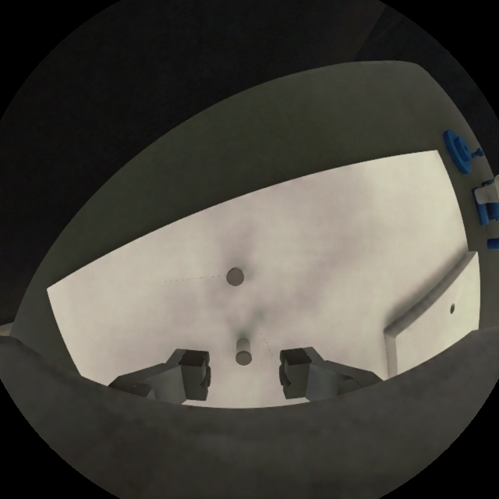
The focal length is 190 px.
left or right from the gripper to the spot at pixel (x=230, y=110)	Left
the spot at pixel (x=337, y=203) from fingertips, gripper axes	5.5cm right; 8.1cm up; 1.8cm forward
the spot at pixel (x=244, y=172) distance from fingertips	10.3cm
